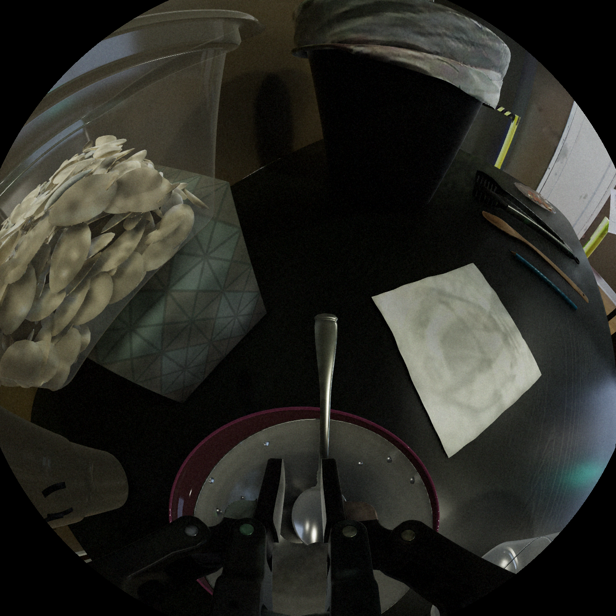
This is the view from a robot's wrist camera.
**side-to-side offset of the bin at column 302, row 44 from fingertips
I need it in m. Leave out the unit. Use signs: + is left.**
0.002

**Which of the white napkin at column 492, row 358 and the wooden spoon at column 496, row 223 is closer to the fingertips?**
white napkin

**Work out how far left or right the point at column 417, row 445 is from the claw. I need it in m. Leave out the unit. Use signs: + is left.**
-0.087

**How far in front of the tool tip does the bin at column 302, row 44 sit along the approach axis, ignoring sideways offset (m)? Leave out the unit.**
0.074

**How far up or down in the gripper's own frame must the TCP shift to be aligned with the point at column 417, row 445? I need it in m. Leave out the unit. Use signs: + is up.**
-0.031

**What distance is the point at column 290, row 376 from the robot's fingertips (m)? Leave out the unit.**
0.089

